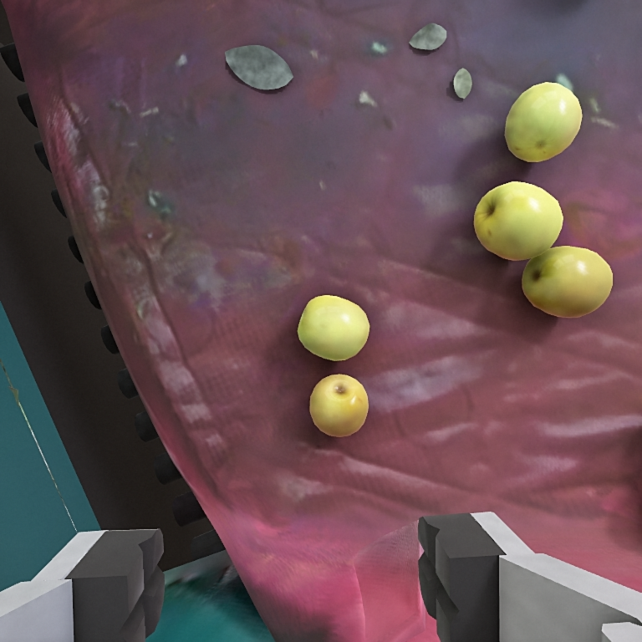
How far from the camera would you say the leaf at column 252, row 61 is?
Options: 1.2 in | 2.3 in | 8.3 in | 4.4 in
8.3 in
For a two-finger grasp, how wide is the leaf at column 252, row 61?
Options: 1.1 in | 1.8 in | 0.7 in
1.1 in
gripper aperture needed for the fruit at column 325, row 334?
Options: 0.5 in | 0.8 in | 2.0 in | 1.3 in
1.3 in
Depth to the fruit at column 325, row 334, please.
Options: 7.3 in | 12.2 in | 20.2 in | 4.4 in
7.3 in
